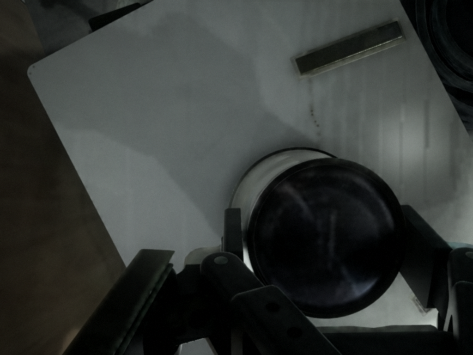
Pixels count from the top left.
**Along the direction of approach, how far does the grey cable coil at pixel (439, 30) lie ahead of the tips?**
About 12.4 centimeters.

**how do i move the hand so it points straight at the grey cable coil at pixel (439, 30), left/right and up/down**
9.7 centimeters right, 7.1 centimeters up.

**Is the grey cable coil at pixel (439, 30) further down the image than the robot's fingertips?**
No.

